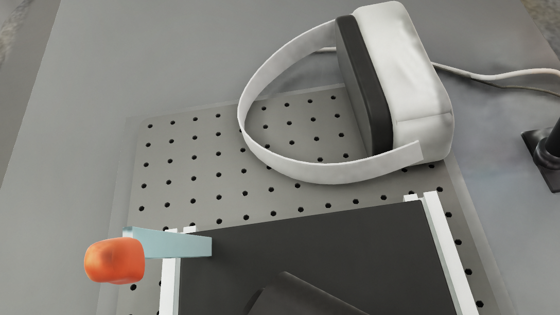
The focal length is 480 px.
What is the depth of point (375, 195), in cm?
43.8
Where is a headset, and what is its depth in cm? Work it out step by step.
Position in the image: (369, 68)
Edge pixels: (250, 149), (434, 68)
Apparent size = sqrt((434 - 250)^2 + (149 - 68)^2) = 201 px
Actual size ≈ 18.5 cm
Depth = focal length * actual size / apparent size = 480 * 18.5 / 201 = 44.2 cm
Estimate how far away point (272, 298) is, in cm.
24.4
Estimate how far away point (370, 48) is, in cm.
44.9
